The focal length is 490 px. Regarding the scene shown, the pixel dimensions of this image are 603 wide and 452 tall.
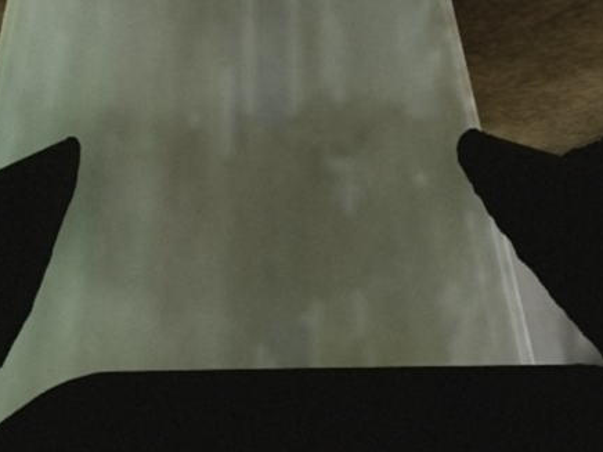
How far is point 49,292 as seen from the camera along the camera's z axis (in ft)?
0.384

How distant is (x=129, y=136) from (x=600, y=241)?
0.102 metres

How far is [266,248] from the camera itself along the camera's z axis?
0.119 meters

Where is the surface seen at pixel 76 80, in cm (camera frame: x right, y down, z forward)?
(-6.6, -4.3, 13.0)

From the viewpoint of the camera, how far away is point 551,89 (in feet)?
1.186

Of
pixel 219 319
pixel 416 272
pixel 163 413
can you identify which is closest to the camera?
pixel 163 413

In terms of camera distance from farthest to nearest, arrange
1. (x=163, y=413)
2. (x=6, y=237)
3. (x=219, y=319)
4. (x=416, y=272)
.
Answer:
(x=416, y=272) > (x=219, y=319) > (x=6, y=237) > (x=163, y=413)

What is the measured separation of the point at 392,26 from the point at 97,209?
104 mm

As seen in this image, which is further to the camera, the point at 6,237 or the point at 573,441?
the point at 6,237

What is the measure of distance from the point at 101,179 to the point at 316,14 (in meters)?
0.077

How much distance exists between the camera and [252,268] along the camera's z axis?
0.117 metres

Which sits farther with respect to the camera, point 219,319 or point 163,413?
point 219,319

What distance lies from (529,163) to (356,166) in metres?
0.041

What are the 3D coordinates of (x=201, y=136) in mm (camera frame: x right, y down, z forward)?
(-26, -24, 123)

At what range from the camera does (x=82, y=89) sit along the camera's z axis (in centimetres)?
12.9

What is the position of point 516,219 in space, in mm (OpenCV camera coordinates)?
(43, -2, 110)

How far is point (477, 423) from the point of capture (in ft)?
0.160

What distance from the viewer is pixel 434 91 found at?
158 millimetres

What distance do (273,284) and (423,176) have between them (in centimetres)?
5.6

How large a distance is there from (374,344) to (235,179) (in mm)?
51

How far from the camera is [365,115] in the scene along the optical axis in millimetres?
137

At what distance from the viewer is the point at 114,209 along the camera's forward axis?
0.118m

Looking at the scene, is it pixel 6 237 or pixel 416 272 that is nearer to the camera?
pixel 6 237
